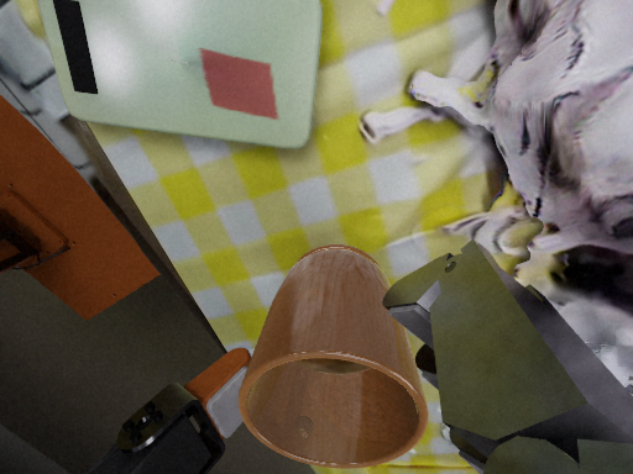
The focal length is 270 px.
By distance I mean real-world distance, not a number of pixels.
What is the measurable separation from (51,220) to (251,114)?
0.852 metres

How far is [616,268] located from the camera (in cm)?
16.5

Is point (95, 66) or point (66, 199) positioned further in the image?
point (66, 199)

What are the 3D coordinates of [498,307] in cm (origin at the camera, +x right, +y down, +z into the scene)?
(4.1, 1.6, 6.0)

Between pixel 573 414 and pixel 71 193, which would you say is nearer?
pixel 573 414

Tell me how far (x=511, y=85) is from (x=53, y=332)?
6.403 feet

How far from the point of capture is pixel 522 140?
6.14 inches

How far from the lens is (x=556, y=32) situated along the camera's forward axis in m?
0.111

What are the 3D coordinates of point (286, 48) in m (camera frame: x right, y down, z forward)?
(-0.016, -0.102, 0.146)

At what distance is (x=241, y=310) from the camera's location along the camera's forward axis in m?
0.243

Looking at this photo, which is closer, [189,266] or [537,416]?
[537,416]

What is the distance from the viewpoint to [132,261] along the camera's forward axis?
2.444 ft

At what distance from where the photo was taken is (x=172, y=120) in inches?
6.53

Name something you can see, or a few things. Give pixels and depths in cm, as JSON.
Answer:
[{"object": "brown mug", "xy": [369, 395], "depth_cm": 14.9}]

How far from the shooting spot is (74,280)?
0.790 meters

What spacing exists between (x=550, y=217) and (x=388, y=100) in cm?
13.4

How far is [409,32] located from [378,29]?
0.017m

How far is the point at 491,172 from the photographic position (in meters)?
0.177
